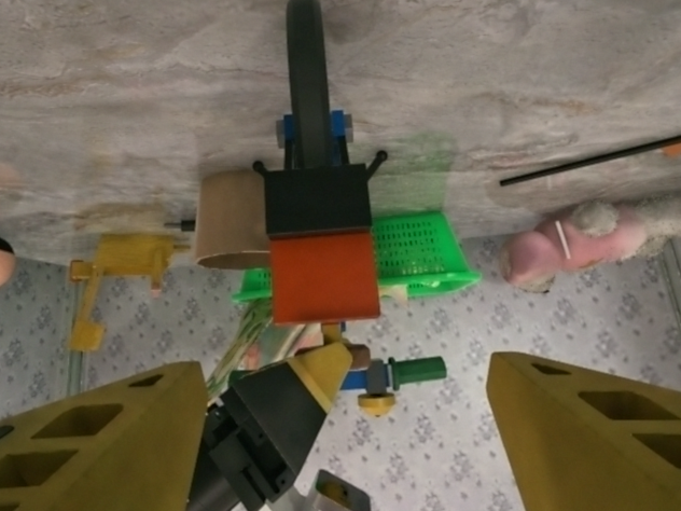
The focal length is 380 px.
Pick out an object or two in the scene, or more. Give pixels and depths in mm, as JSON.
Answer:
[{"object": "bike", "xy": [306, 206], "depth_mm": 122}, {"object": "bell", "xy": [383, 400], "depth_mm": 365}, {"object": "teddy bear", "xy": [573, 251], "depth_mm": 618}, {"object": "reflector", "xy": [327, 294], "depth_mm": 122}, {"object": "yellow toy", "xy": [122, 257], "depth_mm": 548}, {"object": "green plastic basket", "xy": [453, 261], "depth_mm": 542}]

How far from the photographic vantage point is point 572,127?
0.350 metres

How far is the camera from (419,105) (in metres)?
0.287

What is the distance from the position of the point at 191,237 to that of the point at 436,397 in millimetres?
540

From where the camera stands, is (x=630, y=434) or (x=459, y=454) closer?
(x=630, y=434)

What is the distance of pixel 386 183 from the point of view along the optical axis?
0.448 meters

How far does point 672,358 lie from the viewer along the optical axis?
2.432 ft

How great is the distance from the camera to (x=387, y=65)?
0.237 m

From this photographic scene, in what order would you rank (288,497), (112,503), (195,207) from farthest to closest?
(195,207)
(288,497)
(112,503)

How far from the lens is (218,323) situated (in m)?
0.823

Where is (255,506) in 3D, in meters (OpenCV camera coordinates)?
(-0.049, 0.138, 0.221)

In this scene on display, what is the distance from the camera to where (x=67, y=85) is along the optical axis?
0.224 m

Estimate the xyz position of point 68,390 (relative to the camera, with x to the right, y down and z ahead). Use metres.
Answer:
(-0.580, 0.279, 0.799)

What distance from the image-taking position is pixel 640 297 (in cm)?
76.2

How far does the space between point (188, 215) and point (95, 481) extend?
0.482m

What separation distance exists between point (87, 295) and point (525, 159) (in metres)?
0.593

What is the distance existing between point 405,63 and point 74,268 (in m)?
0.556

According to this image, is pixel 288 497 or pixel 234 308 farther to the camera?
pixel 234 308
